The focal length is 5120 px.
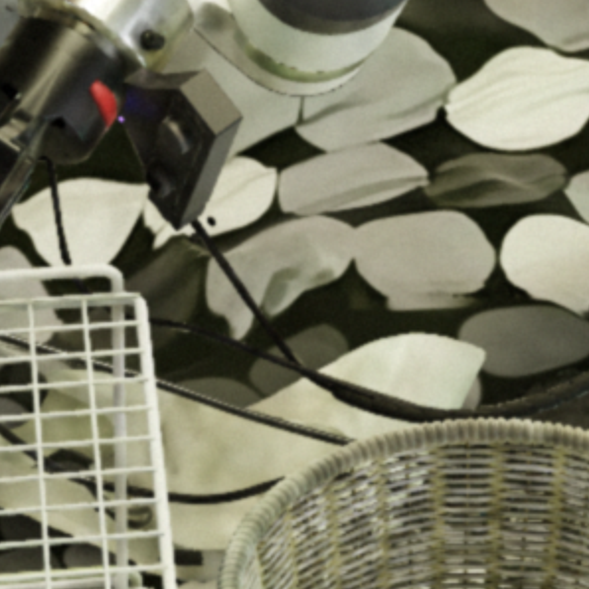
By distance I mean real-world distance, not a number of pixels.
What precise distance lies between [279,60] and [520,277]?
1.414 ft

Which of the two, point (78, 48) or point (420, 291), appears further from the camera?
point (420, 291)

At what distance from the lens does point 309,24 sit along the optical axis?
9.079 ft

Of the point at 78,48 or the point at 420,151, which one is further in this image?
the point at 420,151

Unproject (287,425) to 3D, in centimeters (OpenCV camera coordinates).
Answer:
(-0.4, 7.1, 276.9)

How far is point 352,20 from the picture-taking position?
2.754 metres

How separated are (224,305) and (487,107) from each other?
25.6cm

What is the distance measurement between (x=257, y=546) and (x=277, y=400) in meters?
0.541

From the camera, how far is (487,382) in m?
3.140

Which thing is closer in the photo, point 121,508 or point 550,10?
point 121,508

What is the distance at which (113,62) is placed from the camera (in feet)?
9.199

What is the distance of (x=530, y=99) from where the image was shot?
132.26 inches

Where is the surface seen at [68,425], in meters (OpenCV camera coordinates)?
(-0.136, 0.079, 3.066)

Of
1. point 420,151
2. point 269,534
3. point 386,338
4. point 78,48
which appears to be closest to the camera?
point 269,534

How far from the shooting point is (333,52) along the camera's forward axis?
9.211 feet

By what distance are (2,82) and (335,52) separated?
0.184m

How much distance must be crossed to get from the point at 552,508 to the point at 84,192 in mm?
758

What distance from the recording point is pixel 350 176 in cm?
329.5

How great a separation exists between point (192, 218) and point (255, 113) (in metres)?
0.438

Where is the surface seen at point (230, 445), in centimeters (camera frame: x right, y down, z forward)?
(-3.8, 8.9, 299.7)

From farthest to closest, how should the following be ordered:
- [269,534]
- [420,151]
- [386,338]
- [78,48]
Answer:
[420,151] > [386,338] > [78,48] > [269,534]

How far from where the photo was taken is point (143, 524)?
2.964 meters

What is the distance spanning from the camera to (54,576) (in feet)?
7.797
